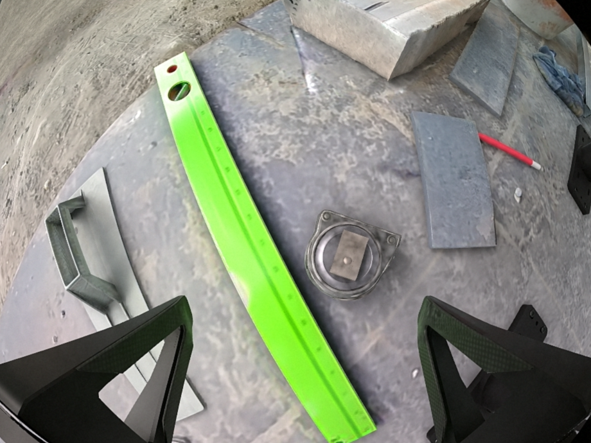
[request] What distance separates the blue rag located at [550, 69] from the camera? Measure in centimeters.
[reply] ~27.2 centimetres
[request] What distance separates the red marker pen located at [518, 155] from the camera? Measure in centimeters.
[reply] ~24.6 centimetres
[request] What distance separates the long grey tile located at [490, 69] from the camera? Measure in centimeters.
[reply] ~27.3 centimetres
